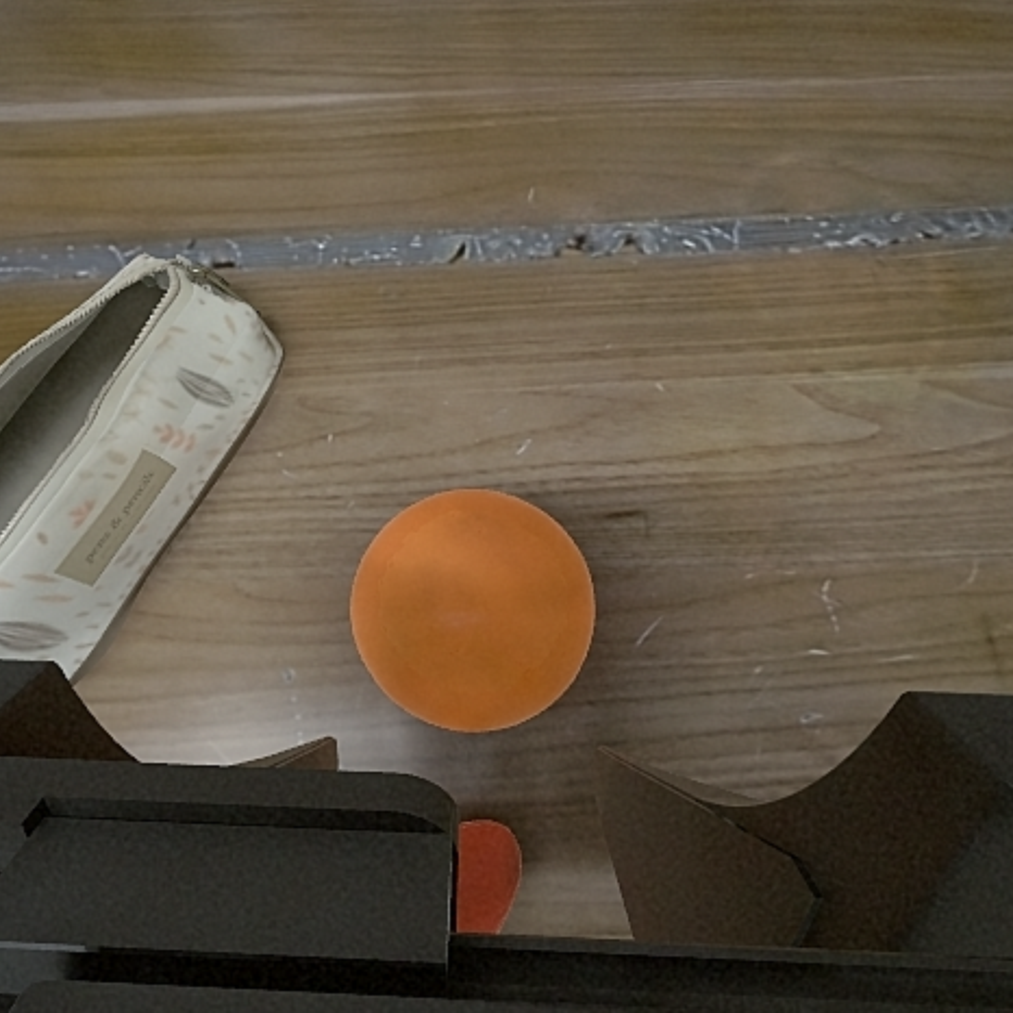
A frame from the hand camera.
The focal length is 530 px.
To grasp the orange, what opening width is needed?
~6.9 cm
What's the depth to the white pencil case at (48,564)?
~17.8 cm
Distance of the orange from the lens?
~13.4 cm
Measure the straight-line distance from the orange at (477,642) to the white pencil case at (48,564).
~15.1 cm
